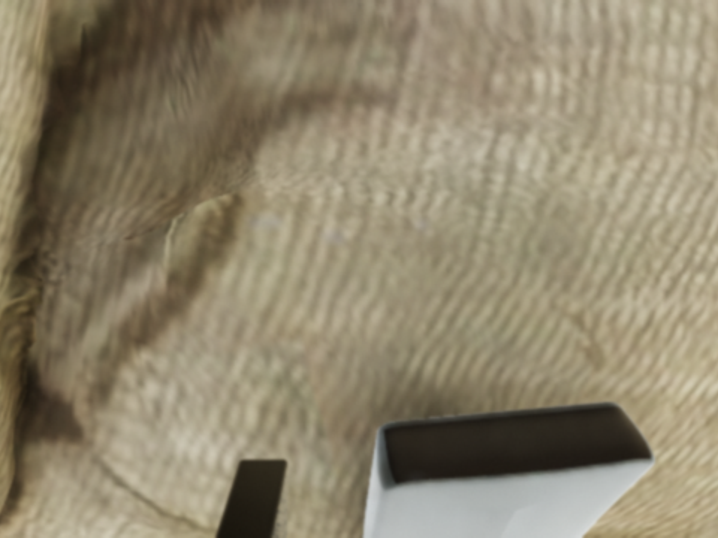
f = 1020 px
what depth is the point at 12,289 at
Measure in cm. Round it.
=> about 20 cm
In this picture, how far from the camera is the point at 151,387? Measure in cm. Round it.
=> about 20 cm
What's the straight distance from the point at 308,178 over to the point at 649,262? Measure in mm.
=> about 66 mm
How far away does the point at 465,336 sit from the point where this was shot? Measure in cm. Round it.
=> about 20 cm
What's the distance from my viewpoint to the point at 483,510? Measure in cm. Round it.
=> about 17 cm
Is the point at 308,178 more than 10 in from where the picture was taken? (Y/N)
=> N
